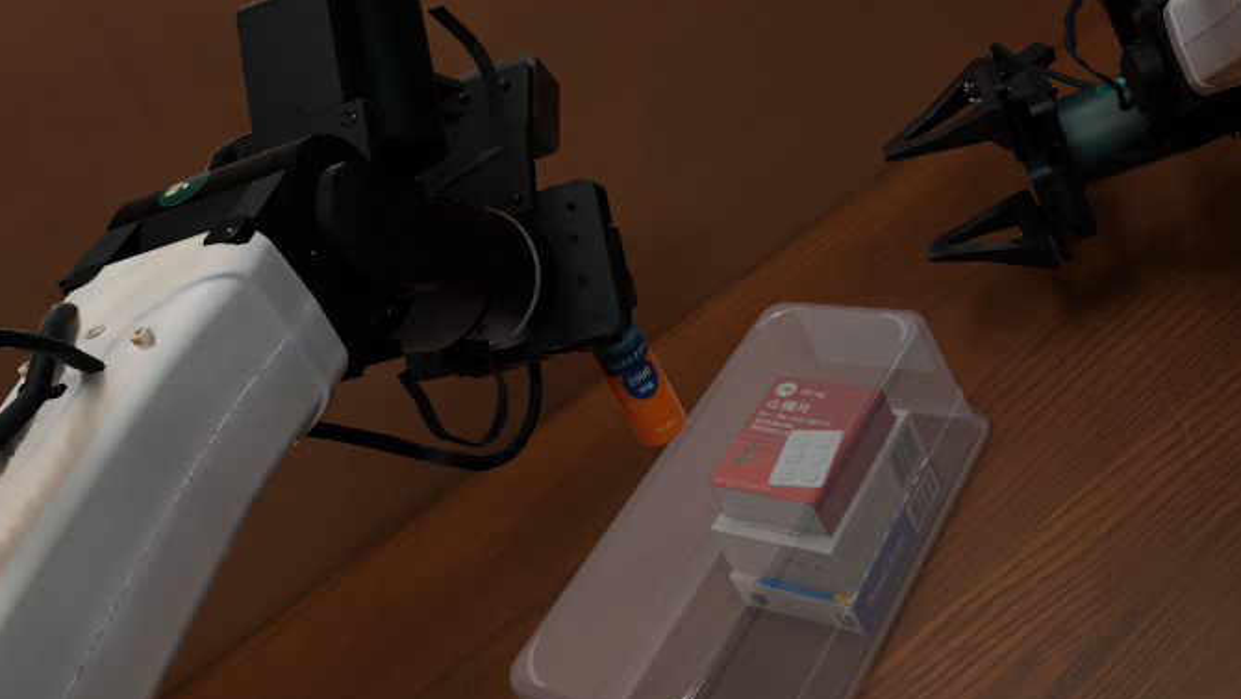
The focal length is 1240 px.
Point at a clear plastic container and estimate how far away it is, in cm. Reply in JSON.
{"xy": [877, 460], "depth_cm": 67.1}
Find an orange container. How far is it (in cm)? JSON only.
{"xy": [647, 390], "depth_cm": 61.8}
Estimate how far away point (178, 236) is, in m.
0.349
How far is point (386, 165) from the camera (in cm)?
43.8
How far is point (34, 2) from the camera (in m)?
0.719
